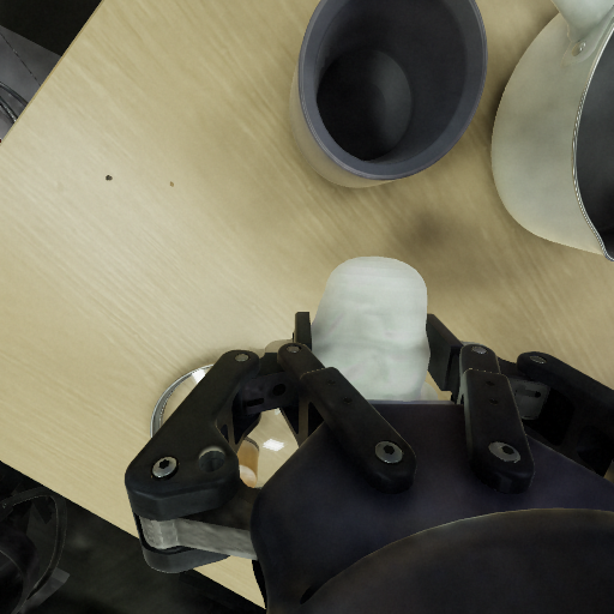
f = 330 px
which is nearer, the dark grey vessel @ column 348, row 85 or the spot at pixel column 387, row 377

That's the spot at pixel column 387, row 377.

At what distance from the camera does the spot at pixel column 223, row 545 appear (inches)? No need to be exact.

Around 3 in.

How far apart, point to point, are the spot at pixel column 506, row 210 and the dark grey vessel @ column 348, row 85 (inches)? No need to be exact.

Straight line: 6 in.

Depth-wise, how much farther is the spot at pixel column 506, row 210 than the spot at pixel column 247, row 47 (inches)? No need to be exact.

by 2 in

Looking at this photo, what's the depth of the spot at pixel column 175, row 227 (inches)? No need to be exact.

Looks like 10 in.

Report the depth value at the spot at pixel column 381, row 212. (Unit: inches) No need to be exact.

Somewhere near 10 in.

